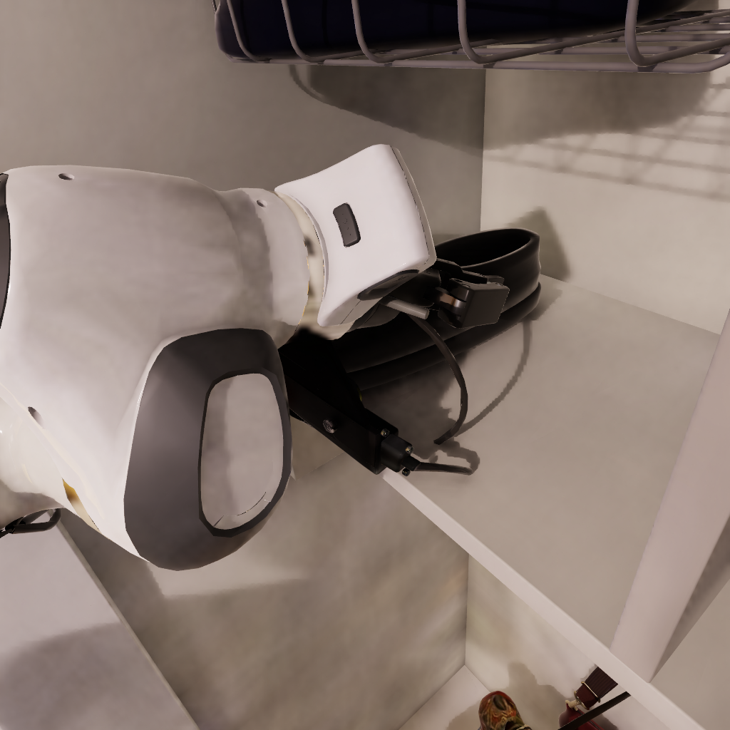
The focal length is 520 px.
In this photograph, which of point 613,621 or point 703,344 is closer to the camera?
point 613,621

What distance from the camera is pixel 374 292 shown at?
26.7 centimetres

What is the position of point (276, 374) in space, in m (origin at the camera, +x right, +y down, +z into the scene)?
(-0.039, 0.004, 0.230)

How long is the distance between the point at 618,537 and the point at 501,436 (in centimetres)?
9.6

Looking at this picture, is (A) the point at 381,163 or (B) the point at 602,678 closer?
(A) the point at 381,163

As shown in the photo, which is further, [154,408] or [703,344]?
[703,344]

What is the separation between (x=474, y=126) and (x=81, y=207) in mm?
445

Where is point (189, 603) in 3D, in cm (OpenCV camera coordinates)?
(-18.5, 25.3, 54.7)

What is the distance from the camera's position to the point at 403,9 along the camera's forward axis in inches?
9.54

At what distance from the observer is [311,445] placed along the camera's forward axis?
1.790 ft

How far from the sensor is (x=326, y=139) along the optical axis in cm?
42.7

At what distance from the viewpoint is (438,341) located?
0.979 feet

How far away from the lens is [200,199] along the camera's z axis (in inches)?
8.50

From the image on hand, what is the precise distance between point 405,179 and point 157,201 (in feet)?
0.376

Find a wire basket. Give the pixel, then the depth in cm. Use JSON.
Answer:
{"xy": [676, 23], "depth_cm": 23.3}

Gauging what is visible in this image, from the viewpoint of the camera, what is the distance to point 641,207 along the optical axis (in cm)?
43.9

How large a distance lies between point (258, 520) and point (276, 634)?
51.8 centimetres

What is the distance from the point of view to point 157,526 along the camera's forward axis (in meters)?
0.205
